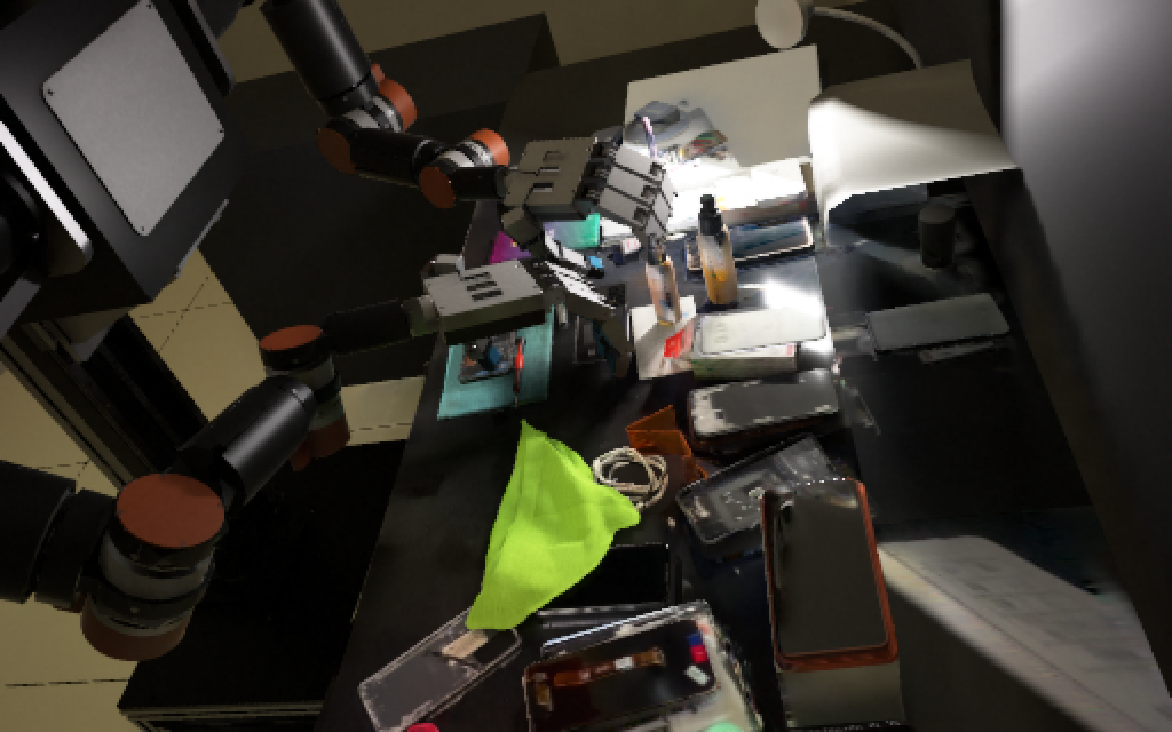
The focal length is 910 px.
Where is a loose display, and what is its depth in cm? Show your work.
Location: (564, 698)
Endpoints: (528, 702), (706, 653)
Size in the image = sqrt((706 - 528)^2 + (702 - 653)^2) = 185 px
Real size: about 15.9 cm
Distance from the camera = focal length * real size / size in the image = 910 * 15.9 / 185 = 78.2 cm
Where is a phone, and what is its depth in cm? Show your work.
Location: (813, 582)
Endpoints: (771, 574), (874, 564)
Size in the image = sqrt((874 - 771)^2 + (574 - 564)^2) = 103 px
Real size: about 8.0 cm
Distance from the camera = focal length * real size / size in the image = 910 * 8.0 / 103 = 70.7 cm
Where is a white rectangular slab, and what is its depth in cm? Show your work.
Location: (774, 325)
Endpoints: (666, 341), (826, 318)
Size in the image = sqrt((826 - 666)^2 + (341 - 318)^2) = 162 px
Real size: about 19.5 cm
Distance from the camera = focal length * real size / size in the image = 910 * 19.5 / 162 = 109.5 cm
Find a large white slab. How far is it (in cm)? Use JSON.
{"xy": [767, 122], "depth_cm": 139.2}
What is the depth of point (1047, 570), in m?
0.78
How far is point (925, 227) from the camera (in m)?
1.07
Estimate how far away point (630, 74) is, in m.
1.74
